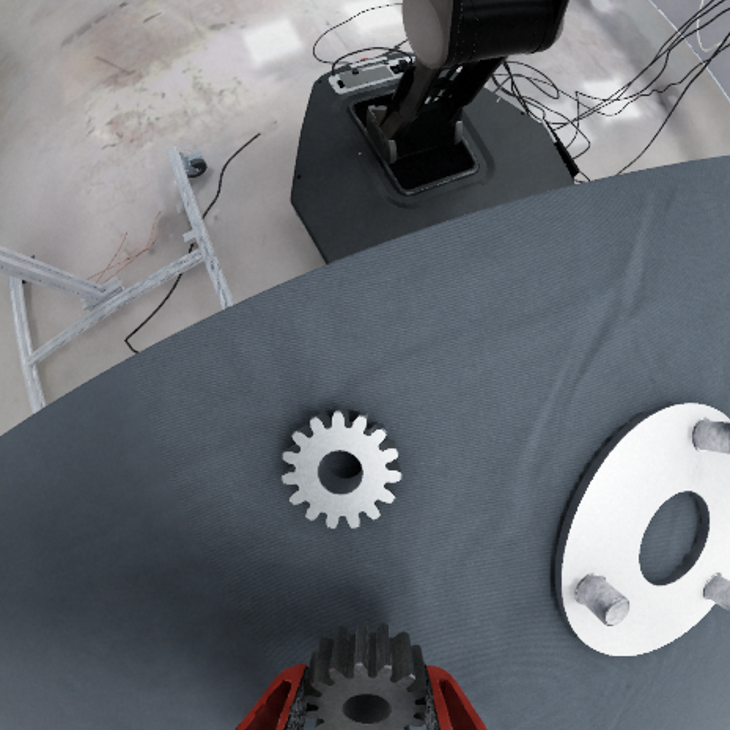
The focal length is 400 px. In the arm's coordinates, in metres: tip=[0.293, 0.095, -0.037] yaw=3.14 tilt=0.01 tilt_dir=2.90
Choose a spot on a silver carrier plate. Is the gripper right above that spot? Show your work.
Silver carrier plate: pixel (608, 564)
Spot straight below the gripper: (367, 607)
Gap right in the picture: about 0.111 m
Gap up in the picture: about 0.016 m
Picture right, in the arm's axes = (cos(yaw), sin(yaw)) = (cos(3.14), sin(3.14)) = (-1.000, 0.002)
Picture up, in the arm's axes = (-sin(yaw), cos(yaw)) = (-0.002, -1.000)
Move = gap right * picture right + gap up * picture up = 0.111 * (-1.000, 0.002) + 0.016 * (-0.002, -1.000) = (-0.111, -0.016) m
New position = tip + move = (0.293, 0.095) + (-0.111, -0.016) = (0.182, 0.079) m
Length of the move = sqrt((-0.111)^2 + (-0.016)^2) = 0.112 m
Lined up (within 0.02 m)? 0.112 >= 0.02, so no
